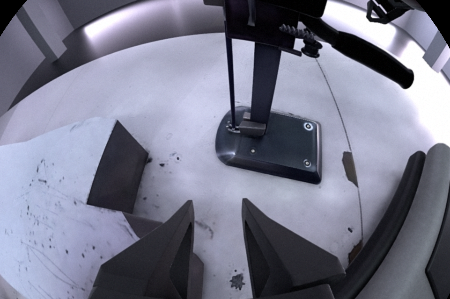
- How far is the spot at <297, 104> laterally from where the fingertips are? Reply in plain English.
- To be in line with the spot at <297, 104>, the fingertips should slide 0.224 m right.
- How far from the tips of my gripper is the spot at <45, 186>? Reply in plain English.
- Straight-line range from the fingertips to the spot at <45, 186>: 0.396 m.
- How far am I from the spot at <106, 131>, measured at the fingertips? Reply in plain English.
- The distance separating the spot at <106, 131> from the fingertips is 0.282 m.
- How far must the jaws travel forward to reach the level of the spot at <297, 104>? Reply in plain English.
- Measured along the approach axis, the fingertips are short of the spot at <297, 104> by 0.374 m.
